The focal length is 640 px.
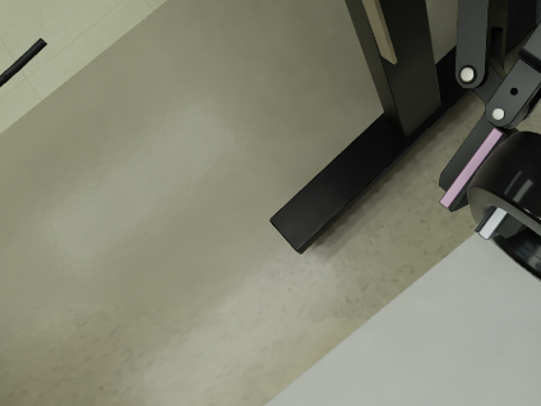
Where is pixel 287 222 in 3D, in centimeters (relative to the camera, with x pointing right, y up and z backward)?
(3.2, -3.3, -109.6)

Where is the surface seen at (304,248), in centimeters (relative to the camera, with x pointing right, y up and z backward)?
(5.9, -7.6, -108.5)

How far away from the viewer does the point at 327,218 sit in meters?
1.076

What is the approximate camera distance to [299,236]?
1082 mm

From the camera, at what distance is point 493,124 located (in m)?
0.236

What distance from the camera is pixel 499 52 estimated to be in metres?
0.248

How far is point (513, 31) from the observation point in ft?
3.493

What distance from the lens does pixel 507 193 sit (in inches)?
7.99

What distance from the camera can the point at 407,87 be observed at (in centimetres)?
93.5

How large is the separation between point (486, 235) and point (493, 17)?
0.274ft

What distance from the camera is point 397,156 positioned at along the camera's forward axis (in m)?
1.069

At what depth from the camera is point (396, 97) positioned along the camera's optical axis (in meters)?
0.935

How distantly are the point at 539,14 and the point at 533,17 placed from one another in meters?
0.944

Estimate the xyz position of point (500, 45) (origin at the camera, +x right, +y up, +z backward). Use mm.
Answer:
(92, 63, -247)
